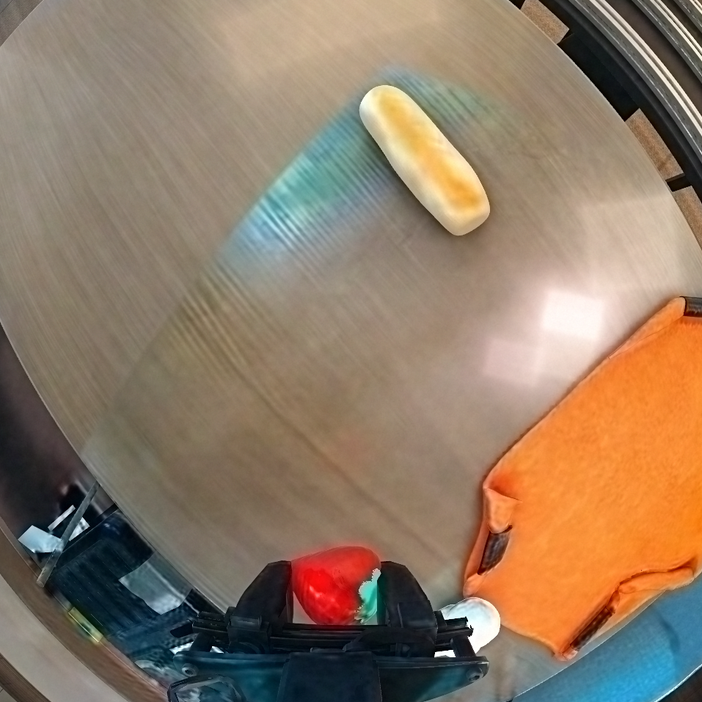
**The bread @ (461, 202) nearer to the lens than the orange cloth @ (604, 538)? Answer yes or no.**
Yes

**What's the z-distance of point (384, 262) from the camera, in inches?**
~8.1 inches

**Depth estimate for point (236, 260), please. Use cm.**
~20.7 centimeters

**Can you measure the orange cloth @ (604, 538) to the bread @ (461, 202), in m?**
~0.256 meters

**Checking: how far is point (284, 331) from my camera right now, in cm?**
~21.2 centimeters

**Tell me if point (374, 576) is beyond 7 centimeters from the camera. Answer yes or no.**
Yes

